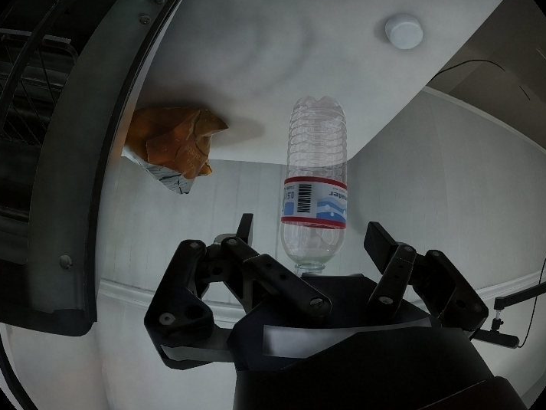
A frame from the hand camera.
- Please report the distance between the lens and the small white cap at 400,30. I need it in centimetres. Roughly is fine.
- around 11 cm
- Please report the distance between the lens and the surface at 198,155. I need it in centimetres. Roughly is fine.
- around 31 cm
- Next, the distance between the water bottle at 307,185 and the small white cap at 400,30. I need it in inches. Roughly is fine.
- around 6 in
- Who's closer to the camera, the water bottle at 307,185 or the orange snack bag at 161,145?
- the water bottle
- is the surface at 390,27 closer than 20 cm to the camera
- yes
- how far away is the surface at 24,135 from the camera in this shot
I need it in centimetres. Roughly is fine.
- around 15 cm
